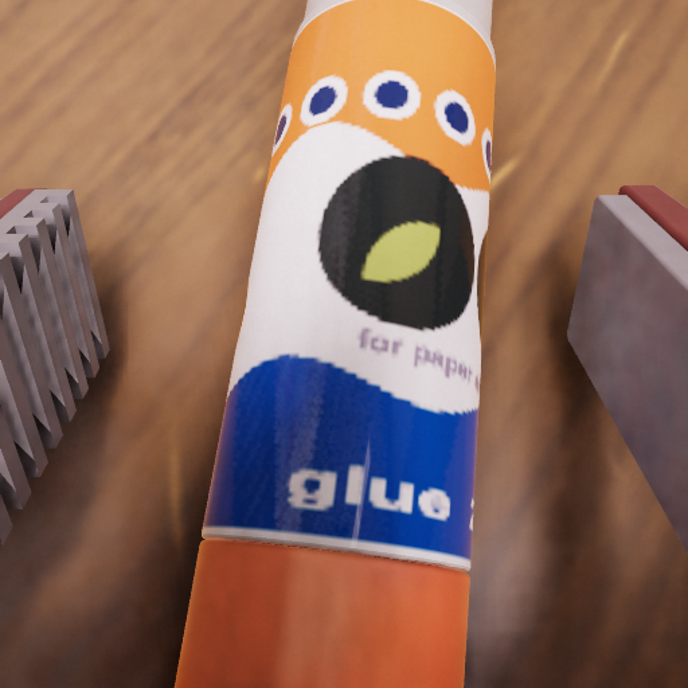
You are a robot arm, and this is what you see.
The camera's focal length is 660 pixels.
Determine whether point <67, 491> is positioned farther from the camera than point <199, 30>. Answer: No
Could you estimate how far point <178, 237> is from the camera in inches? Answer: 3.7 in
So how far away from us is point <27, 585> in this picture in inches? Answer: 3.1 in
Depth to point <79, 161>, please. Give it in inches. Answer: 3.9 in
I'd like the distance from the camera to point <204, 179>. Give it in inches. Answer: 3.9 in
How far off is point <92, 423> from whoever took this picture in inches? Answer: 3.4 in
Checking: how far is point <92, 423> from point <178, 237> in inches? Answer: 1.1 in
